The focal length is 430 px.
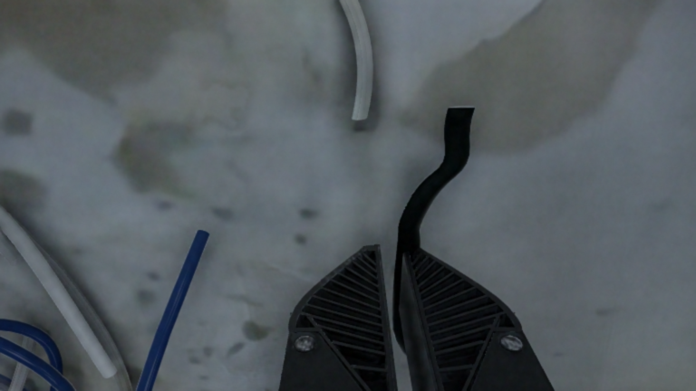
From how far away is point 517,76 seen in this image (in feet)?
0.478

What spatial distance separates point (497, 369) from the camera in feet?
0.304

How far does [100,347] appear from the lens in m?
0.172

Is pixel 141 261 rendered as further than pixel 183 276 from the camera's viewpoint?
Yes

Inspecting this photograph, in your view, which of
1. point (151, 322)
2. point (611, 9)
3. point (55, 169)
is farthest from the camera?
point (151, 322)

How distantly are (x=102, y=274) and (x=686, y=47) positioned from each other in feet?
0.751

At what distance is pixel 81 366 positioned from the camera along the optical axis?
7.80 inches

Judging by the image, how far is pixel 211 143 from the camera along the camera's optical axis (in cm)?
15.6

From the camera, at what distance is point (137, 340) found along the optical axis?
0.192 m

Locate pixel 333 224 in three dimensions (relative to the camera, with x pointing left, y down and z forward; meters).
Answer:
(0.005, 0.011, 0.168)

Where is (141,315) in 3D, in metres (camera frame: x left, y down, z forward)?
(0.088, 0.052, 0.186)

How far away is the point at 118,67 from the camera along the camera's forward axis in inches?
5.71

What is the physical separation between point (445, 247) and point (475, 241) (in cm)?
1.2

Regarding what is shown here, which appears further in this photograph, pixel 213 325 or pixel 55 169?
pixel 213 325

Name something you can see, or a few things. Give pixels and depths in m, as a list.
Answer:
- black tie [460, 146]: 0.128 m
- blue cable [185, 276]: 0.145 m

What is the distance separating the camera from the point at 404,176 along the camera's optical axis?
0.526ft

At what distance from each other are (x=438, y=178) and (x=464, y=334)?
0.045 m

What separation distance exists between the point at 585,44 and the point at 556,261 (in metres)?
0.083
